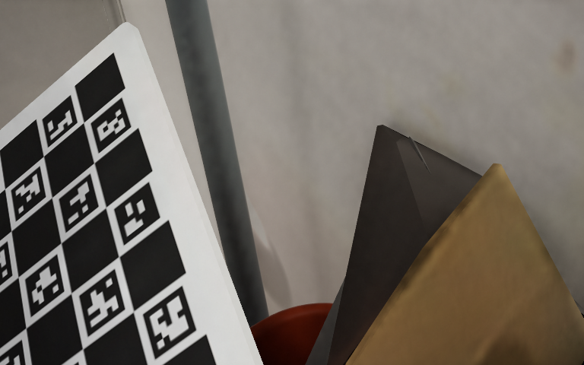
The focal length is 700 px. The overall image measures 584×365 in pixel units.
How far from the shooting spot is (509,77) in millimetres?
268

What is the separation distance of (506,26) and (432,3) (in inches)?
1.84

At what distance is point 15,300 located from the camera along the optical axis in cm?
22.9

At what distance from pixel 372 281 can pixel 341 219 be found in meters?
0.268

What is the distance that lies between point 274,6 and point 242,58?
108 millimetres

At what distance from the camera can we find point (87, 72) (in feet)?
0.843

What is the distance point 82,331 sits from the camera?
0.208 metres

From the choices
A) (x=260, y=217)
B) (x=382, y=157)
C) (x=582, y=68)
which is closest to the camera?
(x=582, y=68)

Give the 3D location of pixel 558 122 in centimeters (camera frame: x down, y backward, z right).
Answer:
(-2.2, -25.1, 9.5)

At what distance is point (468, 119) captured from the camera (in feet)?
0.993

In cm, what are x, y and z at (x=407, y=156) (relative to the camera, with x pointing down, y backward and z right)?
(-1.2, -31.3, 5.1)

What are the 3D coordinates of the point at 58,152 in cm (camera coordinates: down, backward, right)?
(-1.1, -24.8, -8.2)

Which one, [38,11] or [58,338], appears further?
[38,11]

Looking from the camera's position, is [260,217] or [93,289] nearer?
[93,289]

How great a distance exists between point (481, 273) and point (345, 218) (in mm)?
270

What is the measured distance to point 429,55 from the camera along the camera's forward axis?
0.314 m

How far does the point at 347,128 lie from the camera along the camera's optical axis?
424 millimetres

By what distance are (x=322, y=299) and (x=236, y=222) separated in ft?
0.415

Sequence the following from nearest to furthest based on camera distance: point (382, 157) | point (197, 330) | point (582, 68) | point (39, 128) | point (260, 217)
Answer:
1. point (197, 330)
2. point (582, 68)
3. point (39, 128)
4. point (382, 157)
5. point (260, 217)

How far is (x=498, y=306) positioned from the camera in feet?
0.706

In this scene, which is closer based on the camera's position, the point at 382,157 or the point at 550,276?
the point at 550,276

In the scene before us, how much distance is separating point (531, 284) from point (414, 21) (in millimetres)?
142

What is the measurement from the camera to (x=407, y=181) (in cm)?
27.2
